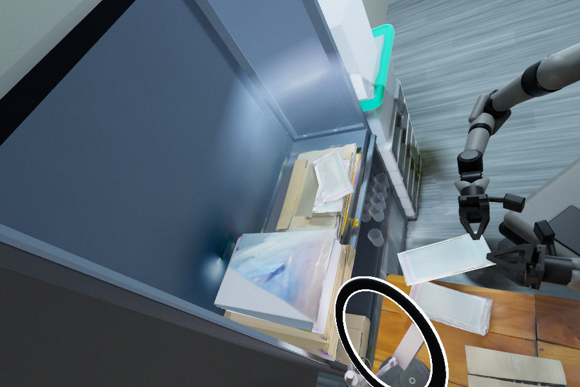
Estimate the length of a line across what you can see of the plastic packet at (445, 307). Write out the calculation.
Actual size ≈ 9.1 cm
Edges: (442, 318), (451, 289)
Size in the image = √((451 − 442)² + (318 − 289)²) = 30 px
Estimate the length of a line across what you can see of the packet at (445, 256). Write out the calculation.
Actual size ≈ 9.0 cm
Edges: (442, 241), (450, 275)
Size in the image = √((450 − 442)² + (275 − 241)²) = 35 px
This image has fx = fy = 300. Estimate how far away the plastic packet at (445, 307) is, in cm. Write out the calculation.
Distance = focal length × actual size / size in the image = 300 × 9.1 / 30 = 91.0 cm
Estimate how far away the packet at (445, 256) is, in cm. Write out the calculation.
Distance = focal length × actual size / size in the image = 300 × 9.0 / 35 = 77.1 cm
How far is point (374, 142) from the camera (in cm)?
109.2
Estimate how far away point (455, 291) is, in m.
0.91
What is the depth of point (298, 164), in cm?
110.0
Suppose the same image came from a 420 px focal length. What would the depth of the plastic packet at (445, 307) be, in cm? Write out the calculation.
Distance = focal length × actual size / size in the image = 420 × 9.1 / 30 = 127.4 cm
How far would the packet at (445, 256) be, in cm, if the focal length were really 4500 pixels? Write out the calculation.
Distance = focal length × actual size / size in the image = 4500 × 9.0 / 35 = 1157.1 cm
